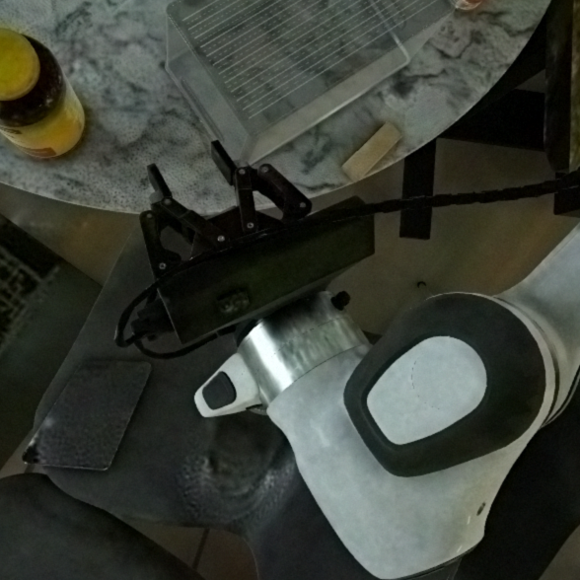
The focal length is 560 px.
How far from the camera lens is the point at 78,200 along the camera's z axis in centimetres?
59.0

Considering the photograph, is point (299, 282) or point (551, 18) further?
point (551, 18)

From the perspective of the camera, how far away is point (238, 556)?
135.5 centimetres

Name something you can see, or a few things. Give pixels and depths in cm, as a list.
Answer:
- dark gray rectangular slab [94, 442]: 84.0 cm

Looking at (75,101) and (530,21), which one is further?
(530,21)

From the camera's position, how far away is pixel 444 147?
1469 mm

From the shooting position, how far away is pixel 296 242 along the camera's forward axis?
1.091 feet

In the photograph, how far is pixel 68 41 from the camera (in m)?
0.591

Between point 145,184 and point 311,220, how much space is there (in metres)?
0.333

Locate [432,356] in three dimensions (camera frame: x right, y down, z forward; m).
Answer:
(0.076, 0.035, 0.307)

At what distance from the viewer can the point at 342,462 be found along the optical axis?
0.341m

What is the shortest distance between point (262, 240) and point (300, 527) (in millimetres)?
605

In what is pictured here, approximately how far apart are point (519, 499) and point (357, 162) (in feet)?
2.302

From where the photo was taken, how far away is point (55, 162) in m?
0.587

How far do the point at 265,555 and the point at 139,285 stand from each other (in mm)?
442

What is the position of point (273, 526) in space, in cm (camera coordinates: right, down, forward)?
(-2.5, 35.5, 86.9)

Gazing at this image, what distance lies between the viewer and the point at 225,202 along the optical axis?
61.9 centimetres

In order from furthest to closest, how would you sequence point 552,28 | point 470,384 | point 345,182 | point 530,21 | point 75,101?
point 552,28, point 530,21, point 345,182, point 75,101, point 470,384
